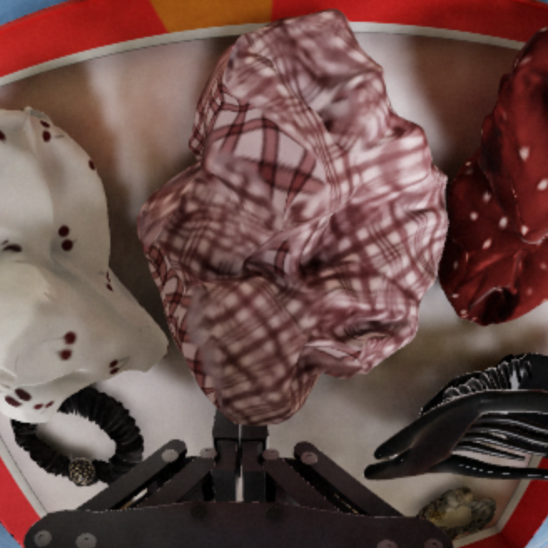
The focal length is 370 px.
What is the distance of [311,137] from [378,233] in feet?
0.099

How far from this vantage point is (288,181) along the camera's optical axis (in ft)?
0.237

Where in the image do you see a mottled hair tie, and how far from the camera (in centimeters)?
(453, 500), 14.2 centimeters

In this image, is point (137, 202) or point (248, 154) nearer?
point (248, 154)

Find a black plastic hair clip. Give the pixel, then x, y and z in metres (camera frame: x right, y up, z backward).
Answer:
[480,406], at (0.063, -0.041, -0.097)

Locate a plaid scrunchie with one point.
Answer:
(339, 179)

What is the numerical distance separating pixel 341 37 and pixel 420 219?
0.044m

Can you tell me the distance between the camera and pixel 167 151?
0.319ft

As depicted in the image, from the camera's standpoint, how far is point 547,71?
4.5cm

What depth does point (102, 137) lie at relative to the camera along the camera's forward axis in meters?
0.095

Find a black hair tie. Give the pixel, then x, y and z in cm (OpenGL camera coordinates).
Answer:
[126, 440], at (-5.3, -6.2, -12.0)

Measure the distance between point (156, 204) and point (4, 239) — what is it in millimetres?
40

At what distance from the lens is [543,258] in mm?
84

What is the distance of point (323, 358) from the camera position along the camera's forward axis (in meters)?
0.095

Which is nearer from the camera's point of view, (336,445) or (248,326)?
(248,326)

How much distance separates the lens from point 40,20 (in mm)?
57

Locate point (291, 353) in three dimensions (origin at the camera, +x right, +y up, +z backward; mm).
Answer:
(4, -17, -81)

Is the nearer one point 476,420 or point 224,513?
point 224,513

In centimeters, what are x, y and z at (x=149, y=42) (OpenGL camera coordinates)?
(-3.4, 6.3, -8.4)

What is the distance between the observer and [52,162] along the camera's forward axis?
7.2cm

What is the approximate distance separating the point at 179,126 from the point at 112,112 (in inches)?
0.82
